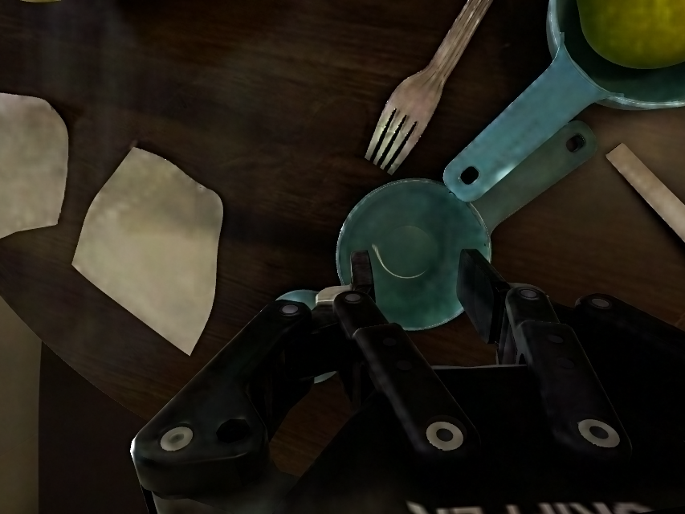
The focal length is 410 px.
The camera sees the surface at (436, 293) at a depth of 9.6in.
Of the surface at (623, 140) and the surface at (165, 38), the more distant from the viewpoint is the surface at (165, 38).
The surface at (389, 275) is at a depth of 10.0in.
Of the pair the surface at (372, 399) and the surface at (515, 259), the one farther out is the surface at (515, 259).
